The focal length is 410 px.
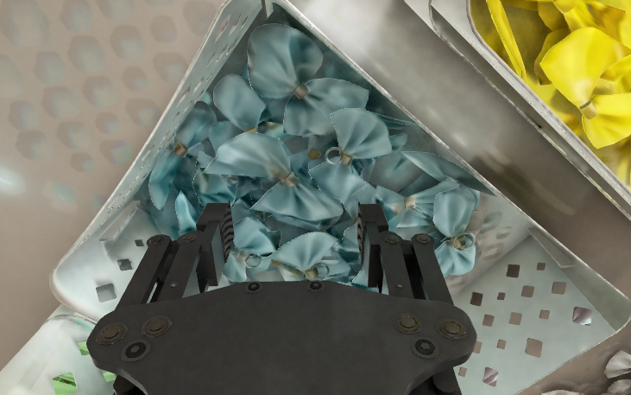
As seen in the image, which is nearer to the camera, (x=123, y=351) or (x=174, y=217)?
(x=123, y=351)

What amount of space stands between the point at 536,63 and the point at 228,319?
0.12 meters

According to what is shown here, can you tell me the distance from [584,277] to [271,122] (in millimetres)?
151

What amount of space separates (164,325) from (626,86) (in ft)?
0.48

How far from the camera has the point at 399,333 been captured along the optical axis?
0.10 meters

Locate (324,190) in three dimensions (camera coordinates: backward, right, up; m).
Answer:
(-0.182, 0.004, 0.003)

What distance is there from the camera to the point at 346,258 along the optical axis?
20.1 centimetres

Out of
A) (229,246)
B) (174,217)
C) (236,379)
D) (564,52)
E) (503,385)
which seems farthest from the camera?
(174,217)

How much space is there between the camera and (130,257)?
18.1 cm

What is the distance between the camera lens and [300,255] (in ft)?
0.64

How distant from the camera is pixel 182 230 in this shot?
0.19m

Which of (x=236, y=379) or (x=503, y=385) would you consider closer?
(x=236, y=379)

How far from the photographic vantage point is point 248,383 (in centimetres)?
8.4

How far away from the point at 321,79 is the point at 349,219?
69 millimetres

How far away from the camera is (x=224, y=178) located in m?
0.18

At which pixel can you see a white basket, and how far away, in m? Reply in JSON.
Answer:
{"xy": [61, 308], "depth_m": 0.155}

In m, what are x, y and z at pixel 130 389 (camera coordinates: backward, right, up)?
(-0.103, -0.047, -0.048)

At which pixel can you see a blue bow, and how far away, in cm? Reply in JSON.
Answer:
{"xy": [245, 158], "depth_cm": 17.2}

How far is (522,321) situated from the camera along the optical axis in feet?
0.62
